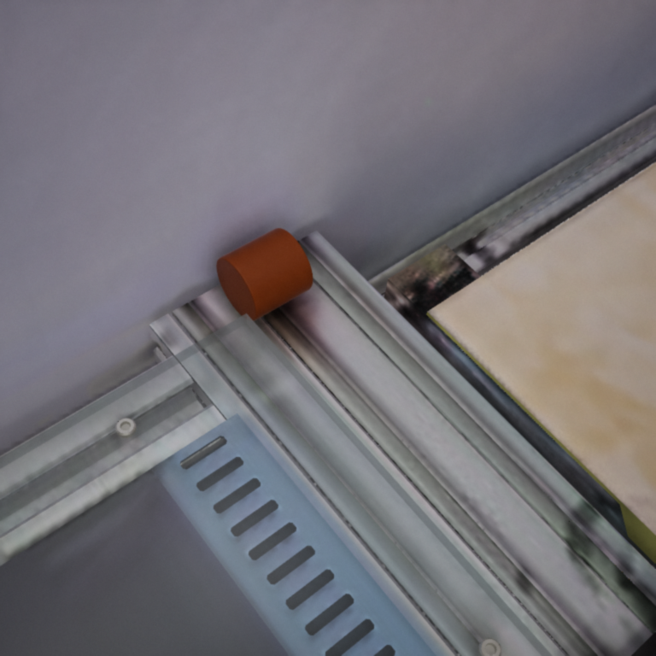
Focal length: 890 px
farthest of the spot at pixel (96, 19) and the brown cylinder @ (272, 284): brown cylinder @ (272, 284)
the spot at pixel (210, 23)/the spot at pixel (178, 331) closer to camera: spot at pixel (210, 23)
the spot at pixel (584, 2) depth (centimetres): 43.1
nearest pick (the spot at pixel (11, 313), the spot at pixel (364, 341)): spot at pixel (11, 313)
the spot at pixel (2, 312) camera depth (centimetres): 31.3
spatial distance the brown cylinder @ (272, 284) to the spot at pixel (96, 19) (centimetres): 13.4
